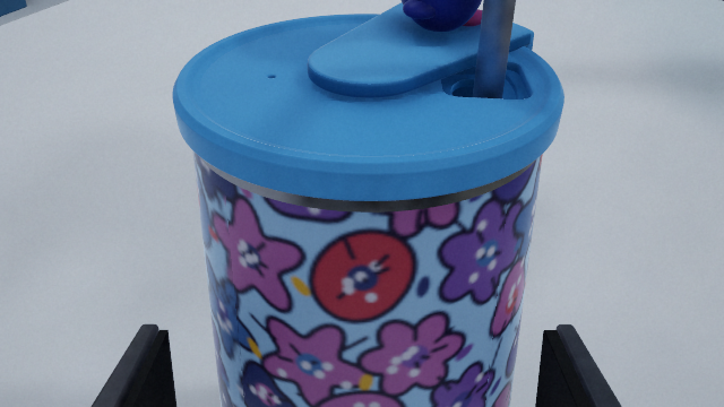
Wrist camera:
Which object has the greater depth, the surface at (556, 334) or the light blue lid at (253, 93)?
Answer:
surface at (556, 334)
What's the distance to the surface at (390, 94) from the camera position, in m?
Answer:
0.141
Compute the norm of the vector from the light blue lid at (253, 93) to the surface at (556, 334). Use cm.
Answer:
8.8
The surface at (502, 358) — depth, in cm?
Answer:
16.3
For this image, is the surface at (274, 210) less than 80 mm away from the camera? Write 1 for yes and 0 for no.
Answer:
0
